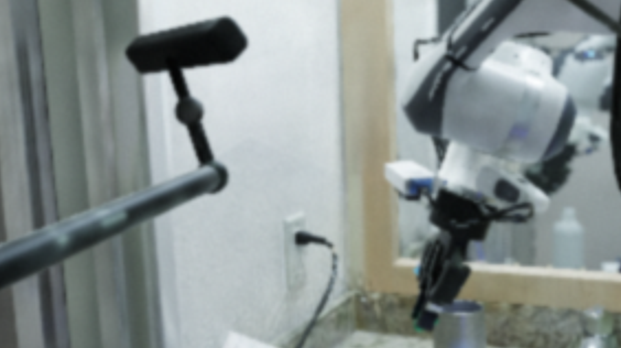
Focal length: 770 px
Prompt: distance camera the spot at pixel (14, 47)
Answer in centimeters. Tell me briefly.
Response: Approximately 94.4 centimetres.

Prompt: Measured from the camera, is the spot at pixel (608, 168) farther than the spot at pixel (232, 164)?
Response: Yes

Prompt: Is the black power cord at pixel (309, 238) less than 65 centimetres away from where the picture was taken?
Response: No

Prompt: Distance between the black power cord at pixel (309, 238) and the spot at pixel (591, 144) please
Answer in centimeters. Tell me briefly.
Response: Looks like 48.4 centimetres.

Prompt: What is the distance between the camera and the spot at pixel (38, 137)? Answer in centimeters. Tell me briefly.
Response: Maybe 98.2 centimetres.

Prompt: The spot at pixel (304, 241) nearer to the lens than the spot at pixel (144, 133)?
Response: No

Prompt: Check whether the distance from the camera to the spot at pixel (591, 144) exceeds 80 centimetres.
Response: Yes

